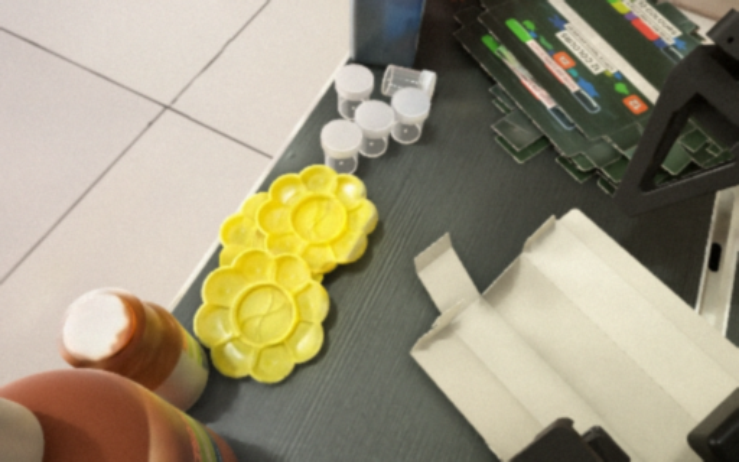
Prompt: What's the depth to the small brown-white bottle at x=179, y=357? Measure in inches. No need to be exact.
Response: The camera is 11 inches from the small brown-white bottle at x=179, y=357.

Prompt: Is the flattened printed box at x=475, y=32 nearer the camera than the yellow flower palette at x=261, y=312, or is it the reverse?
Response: The yellow flower palette is nearer the lens.

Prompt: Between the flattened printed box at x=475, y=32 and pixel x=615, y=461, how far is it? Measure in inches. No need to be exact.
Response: Looks like 14 inches.

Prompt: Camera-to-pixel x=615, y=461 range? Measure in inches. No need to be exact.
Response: Close to 9 inches.

